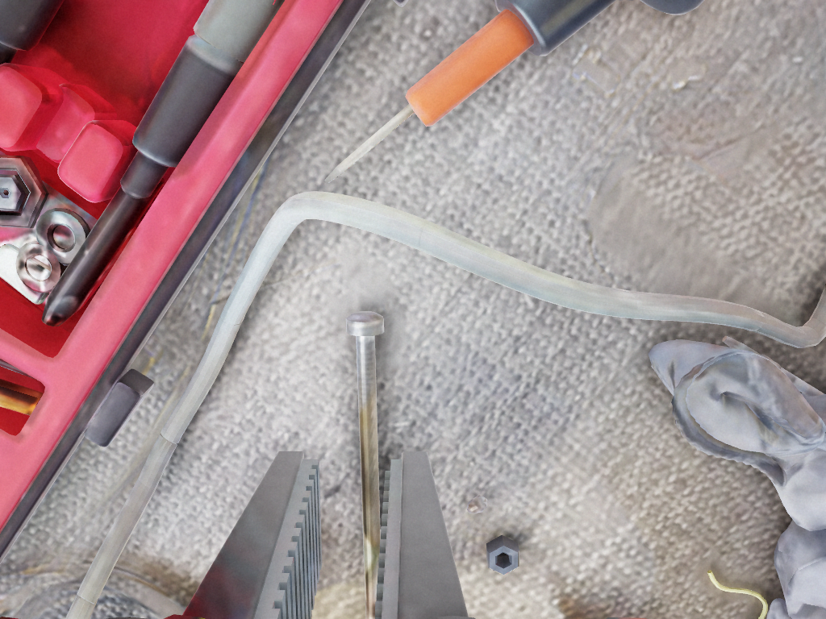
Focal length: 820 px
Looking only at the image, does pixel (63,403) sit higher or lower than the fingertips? higher
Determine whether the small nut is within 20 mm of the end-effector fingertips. no
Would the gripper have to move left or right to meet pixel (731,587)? right
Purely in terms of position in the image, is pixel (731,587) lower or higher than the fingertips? lower
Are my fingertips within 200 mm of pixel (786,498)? yes
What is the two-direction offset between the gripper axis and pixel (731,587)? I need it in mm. right 78 and down 25
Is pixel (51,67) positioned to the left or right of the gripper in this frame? left
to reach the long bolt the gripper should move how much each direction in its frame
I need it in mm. right 3, up 8 and forward 12
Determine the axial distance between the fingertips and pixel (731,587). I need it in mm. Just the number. 15
